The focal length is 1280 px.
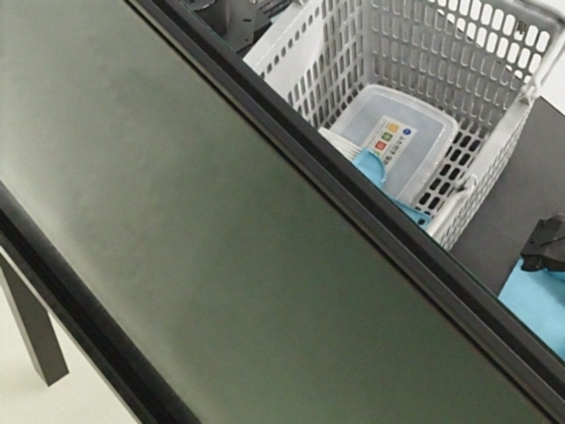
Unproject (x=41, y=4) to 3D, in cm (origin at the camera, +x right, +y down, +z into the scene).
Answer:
(-19.4, -16.7, 102.9)

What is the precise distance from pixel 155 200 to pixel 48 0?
18.7 centimetres

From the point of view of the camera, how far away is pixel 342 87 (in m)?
1.893

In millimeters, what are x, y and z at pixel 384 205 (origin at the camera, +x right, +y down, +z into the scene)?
(54, -3, 669)

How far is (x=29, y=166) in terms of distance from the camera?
140.3 cm

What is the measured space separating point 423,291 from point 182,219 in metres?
0.411

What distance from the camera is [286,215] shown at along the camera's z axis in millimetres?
826

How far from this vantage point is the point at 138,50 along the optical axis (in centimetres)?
89.6

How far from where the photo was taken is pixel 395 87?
6.195 feet

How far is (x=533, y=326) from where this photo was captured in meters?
1.643

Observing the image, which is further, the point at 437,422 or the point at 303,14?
the point at 303,14

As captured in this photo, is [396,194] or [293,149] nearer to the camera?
[293,149]

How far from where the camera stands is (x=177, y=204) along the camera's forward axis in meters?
1.022

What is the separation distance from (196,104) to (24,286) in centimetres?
138.3

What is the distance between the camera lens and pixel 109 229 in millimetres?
1257

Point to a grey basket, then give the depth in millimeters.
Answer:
(285, 81), 1679 millimeters

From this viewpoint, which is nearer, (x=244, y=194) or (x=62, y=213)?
(x=244, y=194)

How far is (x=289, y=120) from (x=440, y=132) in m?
1.042
